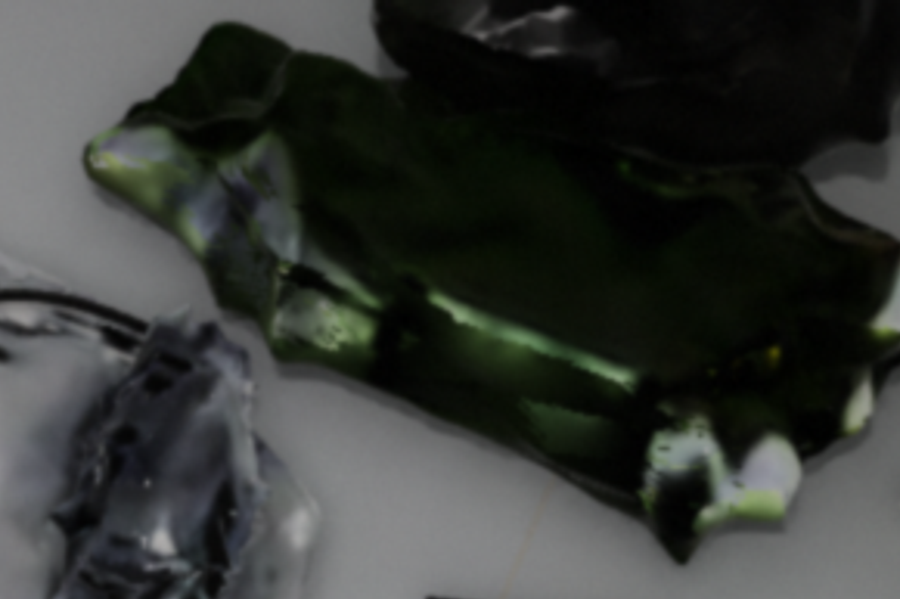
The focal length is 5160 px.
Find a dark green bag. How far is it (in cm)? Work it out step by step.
Pixel: (681, 274)
Edges: (174, 83), (859, 428)
Size in the image = sqrt((859 - 174)^2 + (428 - 83)^2) = 767 px
True size ≈ 22.9 cm
Depth = focal length * true size / size in the image = 5160 * 22.9 / 767 = 154.1 cm
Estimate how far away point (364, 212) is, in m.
1.506
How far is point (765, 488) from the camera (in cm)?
151.2
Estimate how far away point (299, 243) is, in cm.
150.4
